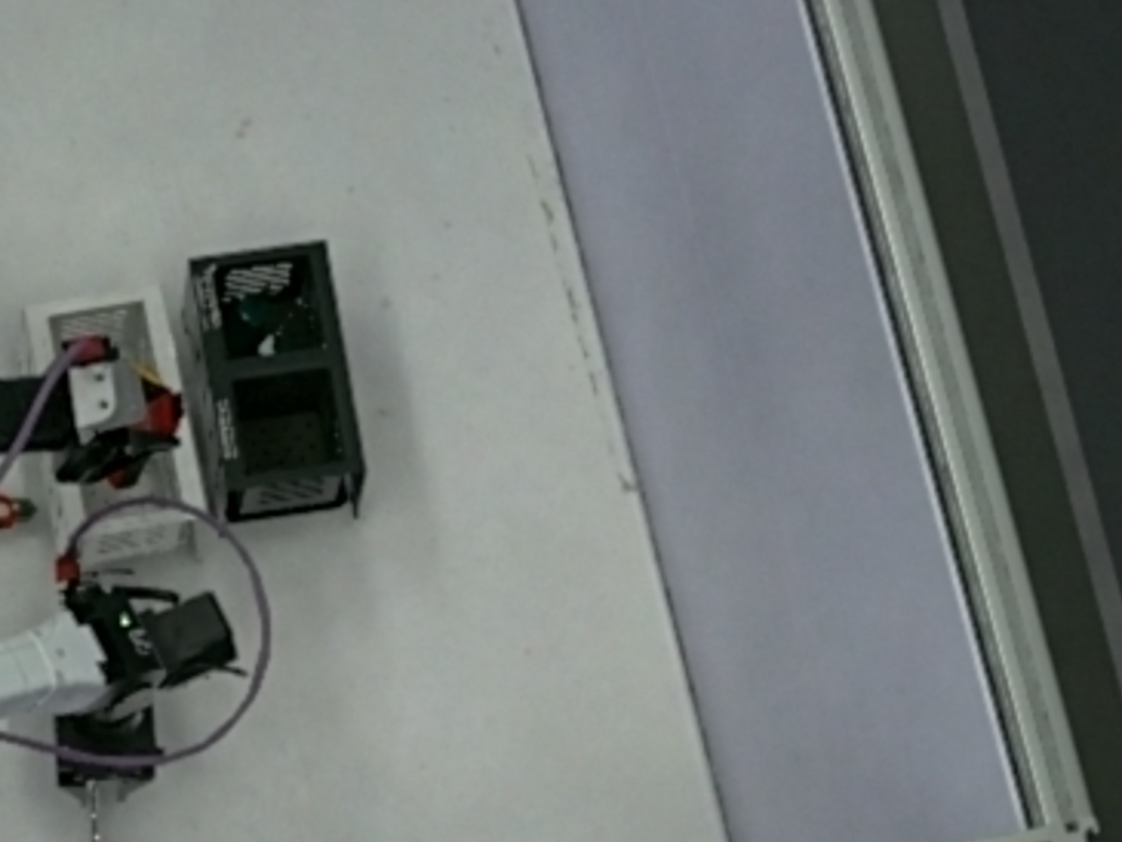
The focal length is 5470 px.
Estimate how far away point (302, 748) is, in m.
4.25
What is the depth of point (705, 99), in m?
3.81
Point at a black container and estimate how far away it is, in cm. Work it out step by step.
Location: (250, 397)
Edges: (200, 400), (349, 375)
Size in pixels = √((349 − 200)² + (400 − 375)²) = 151 px
Real size ≈ 12.1 cm
Distance from the camera = focal length × real size / size in pixels = 5470 × 12.1 / 151 = 438.3 cm
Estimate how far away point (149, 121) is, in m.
4.38
